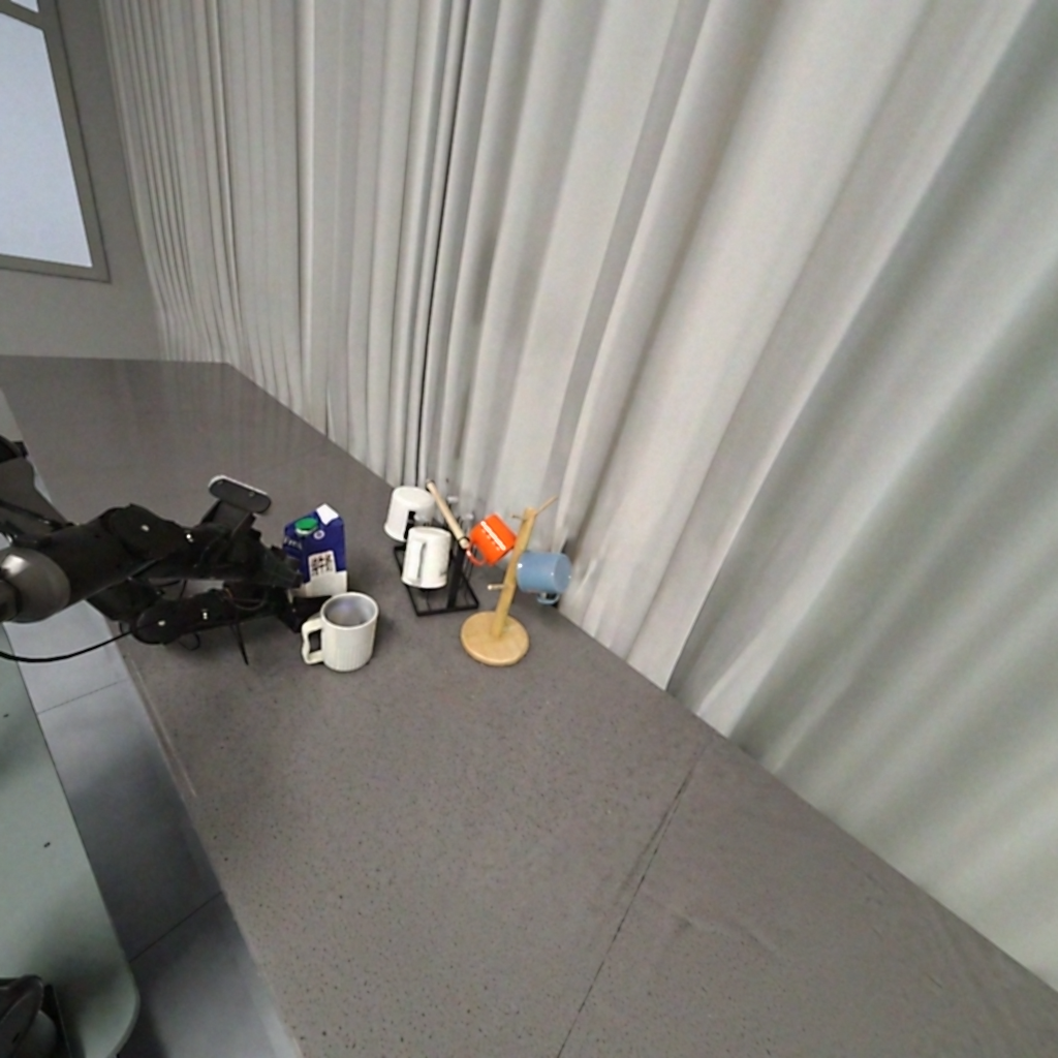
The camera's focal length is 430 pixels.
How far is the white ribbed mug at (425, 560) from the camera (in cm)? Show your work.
Physical span ~ 11.2 cm
Opposite edges: (423, 586), (429, 528)
Apparent span = sqrt((429 - 423)**2 + (586 - 528)**2) = 58 px
Depth = focal length * physical span / apparent span = 430 * 11.2 / 58 = 83.0 cm
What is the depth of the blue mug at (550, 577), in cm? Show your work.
Physical span ~ 9.1 cm
Opposite edges: (516, 573), (570, 580)
Apparent span = sqrt((570 - 516)**2 + (580 - 573)**2) = 54 px
Depth = focal length * physical span / apparent span = 430 * 9.1 / 54 = 72.5 cm
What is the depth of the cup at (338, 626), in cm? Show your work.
Physical span ~ 11.7 cm
Opposite edges: (333, 668), (343, 594)
Apparent span = sqrt((343 - 333)**2 + (668 - 594)**2) = 75 px
Depth = focal length * physical span / apparent span = 430 * 11.7 / 75 = 67.1 cm
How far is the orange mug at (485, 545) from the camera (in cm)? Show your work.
Physical span ~ 8.4 cm
Opposite edges: (471, 559), (507, 525)
Apparent span = sqrt((507 - 471)**2 + (559 - 525)**2) = 50 px
Depth = focal length * physical span / apparent span = 430 * 8.4 / 50 = 72.2 cm
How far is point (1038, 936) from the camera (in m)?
0.548
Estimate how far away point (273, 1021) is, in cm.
69.6
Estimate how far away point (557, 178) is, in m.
0.777
